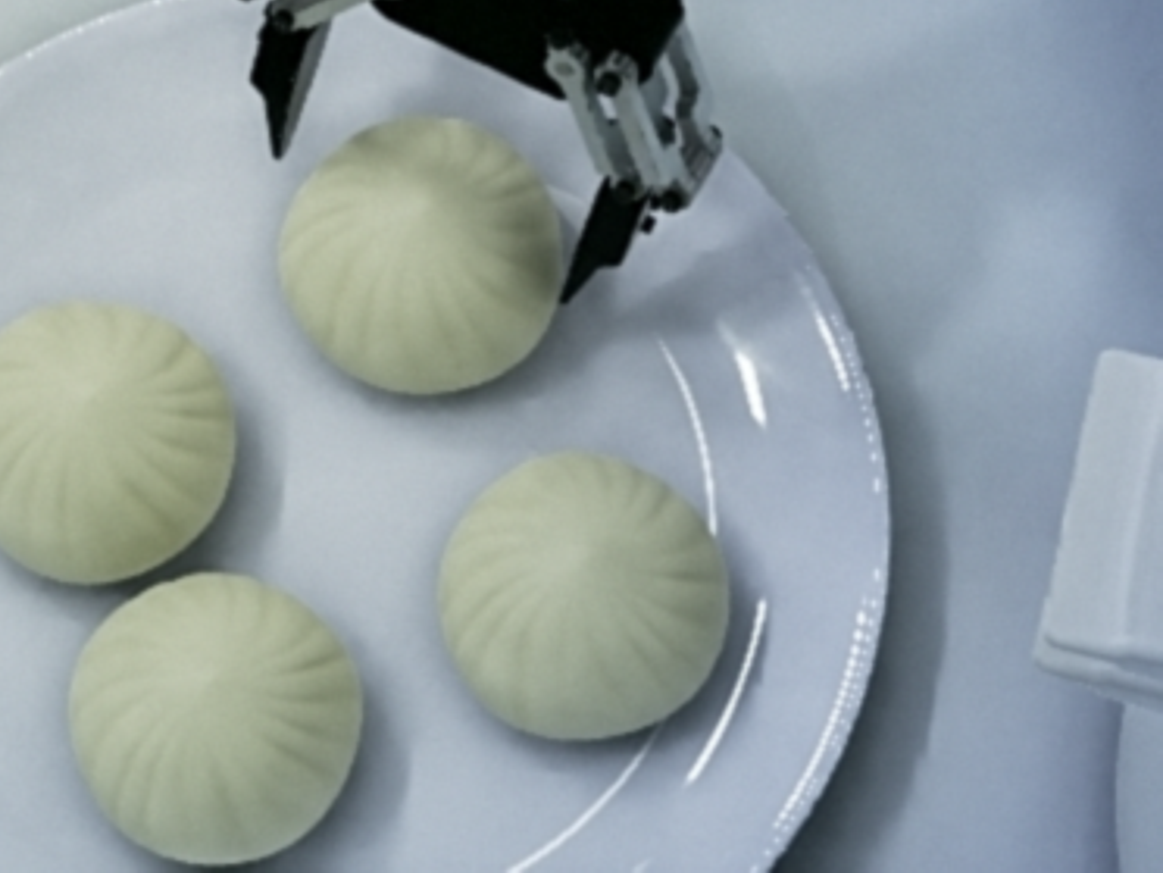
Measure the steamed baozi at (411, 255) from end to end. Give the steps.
True span ≈ 7.8 cm
Edges: (279, 255), (561, 255)
Span in the image = 561 − 279 = 282 px
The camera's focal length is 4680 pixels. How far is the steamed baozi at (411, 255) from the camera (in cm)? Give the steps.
Distance = focal length × true span / span in the image = 4680 × 7.8 / 282 = 129.4 cm
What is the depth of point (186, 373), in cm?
127.6
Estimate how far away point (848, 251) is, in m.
1.33
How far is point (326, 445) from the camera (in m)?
1.31
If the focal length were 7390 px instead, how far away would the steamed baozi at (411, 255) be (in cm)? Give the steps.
Distance = focal length × true span / span in the image = 7390 × 7.8 / 282 = 204.4 cm
